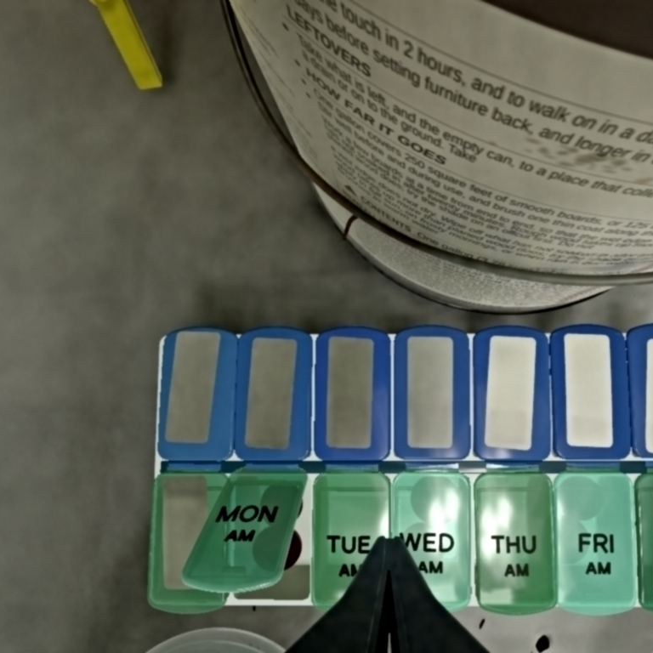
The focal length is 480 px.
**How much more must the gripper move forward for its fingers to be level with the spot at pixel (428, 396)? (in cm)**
5.1

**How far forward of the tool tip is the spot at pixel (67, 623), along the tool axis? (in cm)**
2.4

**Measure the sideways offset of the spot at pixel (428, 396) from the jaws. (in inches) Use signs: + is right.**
0.5

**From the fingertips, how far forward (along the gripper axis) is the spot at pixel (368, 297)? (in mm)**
100

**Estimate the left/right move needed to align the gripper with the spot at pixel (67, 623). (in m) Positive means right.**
-0.123

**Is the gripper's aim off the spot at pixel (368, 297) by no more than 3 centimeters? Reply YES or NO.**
YES

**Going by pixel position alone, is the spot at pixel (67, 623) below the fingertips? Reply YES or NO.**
YES

